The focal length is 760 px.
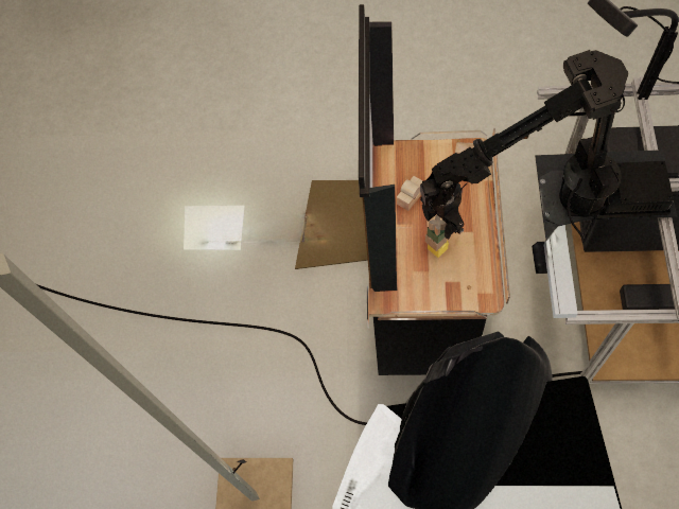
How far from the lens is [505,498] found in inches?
52.32

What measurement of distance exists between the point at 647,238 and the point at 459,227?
0.689m

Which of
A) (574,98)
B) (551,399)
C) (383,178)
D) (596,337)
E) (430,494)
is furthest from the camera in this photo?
(596,337)

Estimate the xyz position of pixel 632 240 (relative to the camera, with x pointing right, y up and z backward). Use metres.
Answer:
(0.694, 0.034, -1.807)

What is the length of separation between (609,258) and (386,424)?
0.794 m

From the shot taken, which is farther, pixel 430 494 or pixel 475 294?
pixel 475 294

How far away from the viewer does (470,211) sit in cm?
153.1

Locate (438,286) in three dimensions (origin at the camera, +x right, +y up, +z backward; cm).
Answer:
(19.0, -6.2, -146.4)

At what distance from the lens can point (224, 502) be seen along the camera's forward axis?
182.3cm

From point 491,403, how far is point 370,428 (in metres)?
0.247

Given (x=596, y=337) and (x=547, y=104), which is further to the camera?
(x=596, y=337)

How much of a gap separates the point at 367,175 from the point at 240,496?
1.007 meters

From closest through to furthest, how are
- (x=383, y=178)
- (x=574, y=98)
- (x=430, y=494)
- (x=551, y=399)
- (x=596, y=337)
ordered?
(x=574, y=98)
(x=430, y=494)
(x=551, y=399)
(x=383, y=178)
(x=596, y=337)

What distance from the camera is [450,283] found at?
146.5 centimetres

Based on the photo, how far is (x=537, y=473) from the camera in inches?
53.06

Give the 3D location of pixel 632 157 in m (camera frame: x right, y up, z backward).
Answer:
(0.580, 0.192, -1.512)

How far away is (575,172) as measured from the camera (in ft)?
4.635

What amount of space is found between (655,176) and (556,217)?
194mm

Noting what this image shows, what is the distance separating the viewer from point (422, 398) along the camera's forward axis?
52.11 inches

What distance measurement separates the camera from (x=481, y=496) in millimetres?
1314

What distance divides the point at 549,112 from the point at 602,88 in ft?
0.276

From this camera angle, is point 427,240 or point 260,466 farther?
point 260,466

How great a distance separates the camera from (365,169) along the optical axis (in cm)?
116.3
